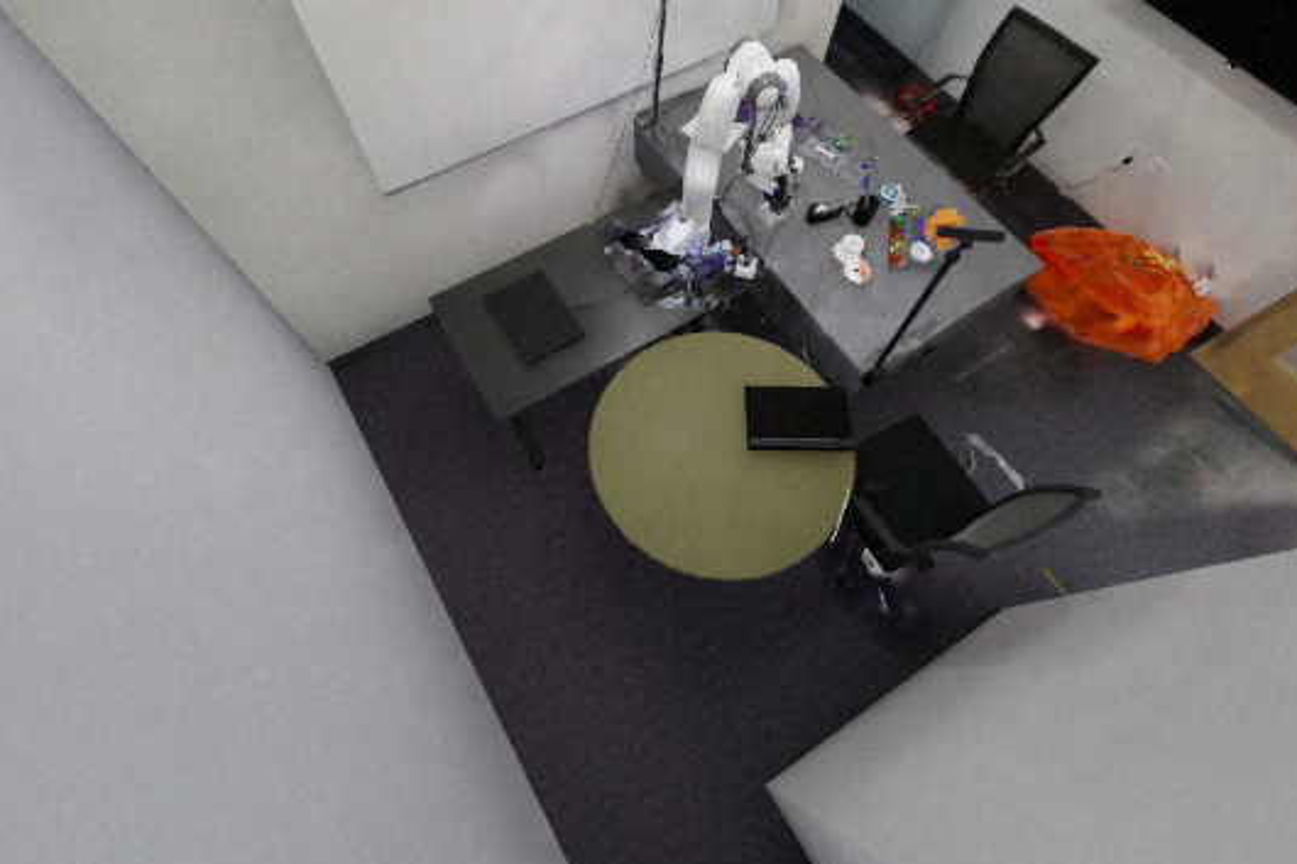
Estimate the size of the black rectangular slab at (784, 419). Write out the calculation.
Real size ~ 35.4 cm
Edges: (746, 419), (848, 419)
Size in the image = 848 - 746 = 102 px
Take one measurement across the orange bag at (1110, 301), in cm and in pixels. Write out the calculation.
Real size ~ 51.8 cm
Edges: (1095, 344), (1134, 237)
Size in the image = sqrt((1134 - 1095)**2 + (344 - 237)**2) = 114 px
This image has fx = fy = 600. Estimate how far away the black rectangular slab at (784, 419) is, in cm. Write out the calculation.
Depth = focal length * real size / size in the image = 600 * 35.4 / 102 = 208.2 cm
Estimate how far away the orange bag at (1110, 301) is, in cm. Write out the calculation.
Depth = focal length * real size / size in the image = 600 * 51.8 / 114 = 272.6 cm
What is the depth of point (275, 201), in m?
2.097
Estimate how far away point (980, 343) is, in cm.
301.5
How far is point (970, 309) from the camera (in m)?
2.236
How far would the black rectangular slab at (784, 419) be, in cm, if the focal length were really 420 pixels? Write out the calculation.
Depth = focal length * real size / size in the image = 420 * 35.4 / 102 = 145.8 cm
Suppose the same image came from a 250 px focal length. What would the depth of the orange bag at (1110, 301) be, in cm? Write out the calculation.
Depth = focal length * real size / size in the image = 250 * 51.8 / 114 = 113.6 cm
